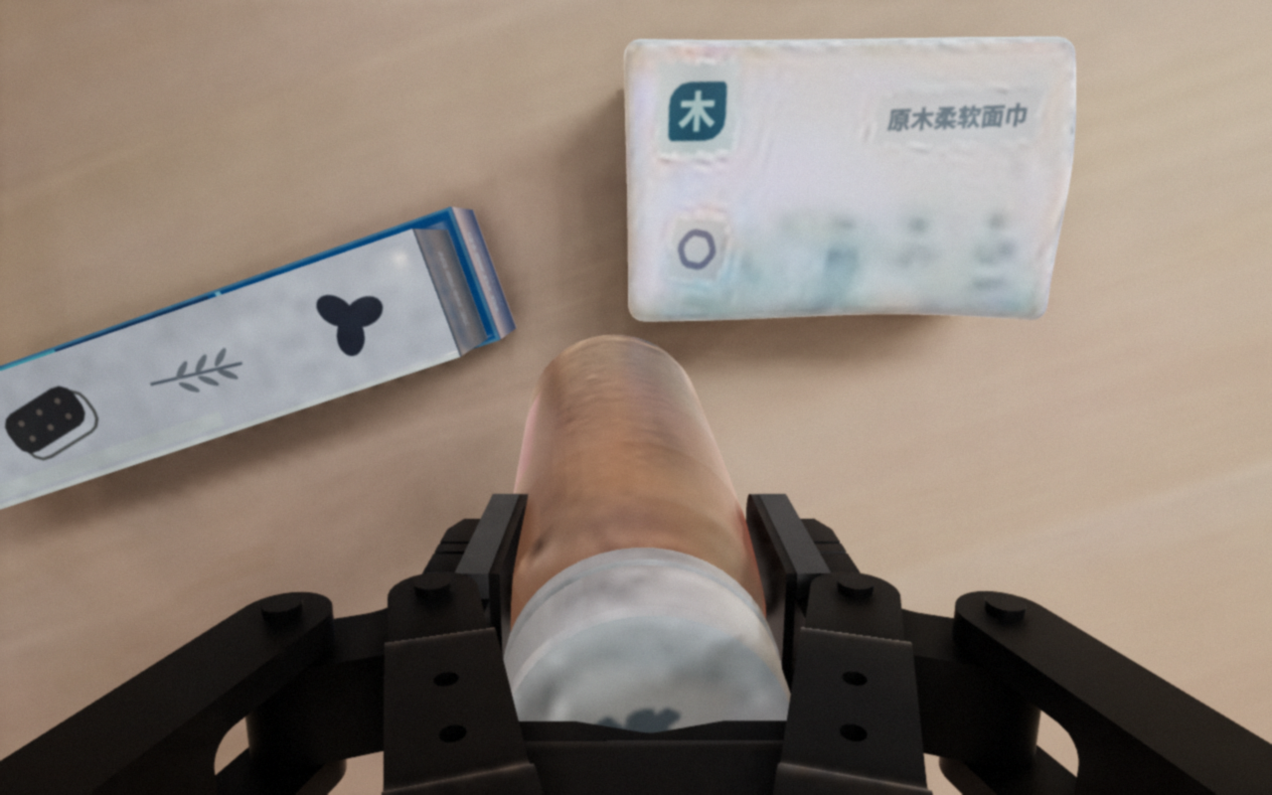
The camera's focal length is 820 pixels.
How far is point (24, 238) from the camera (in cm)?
35.2
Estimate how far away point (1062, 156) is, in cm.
26.6
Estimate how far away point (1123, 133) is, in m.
0.338
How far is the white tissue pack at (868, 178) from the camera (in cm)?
26.8
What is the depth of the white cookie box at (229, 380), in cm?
26.9
